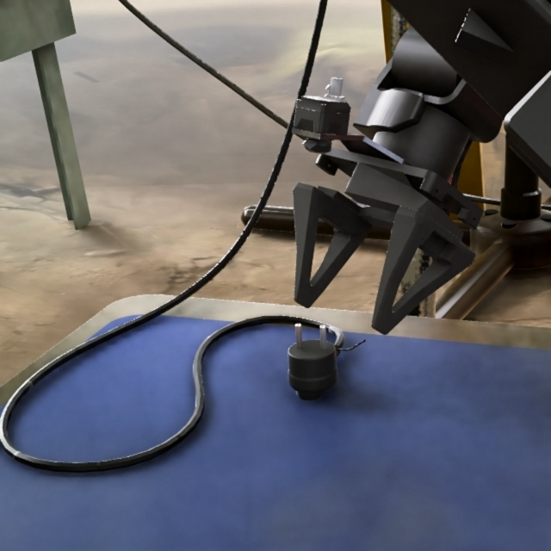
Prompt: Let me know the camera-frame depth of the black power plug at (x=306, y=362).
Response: The camera is 974 millimetres from the black power plug at (x=306, y=362).

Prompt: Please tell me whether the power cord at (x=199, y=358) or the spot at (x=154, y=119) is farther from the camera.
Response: It would be the spot at (x=154, y=119).

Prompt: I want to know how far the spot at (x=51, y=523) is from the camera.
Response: I'd estimate 846 millimetres.

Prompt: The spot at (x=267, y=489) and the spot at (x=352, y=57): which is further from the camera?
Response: The spot at (x=352, y=57), I'd say.

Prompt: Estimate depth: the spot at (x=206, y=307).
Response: I'd say 1159 millimetres.

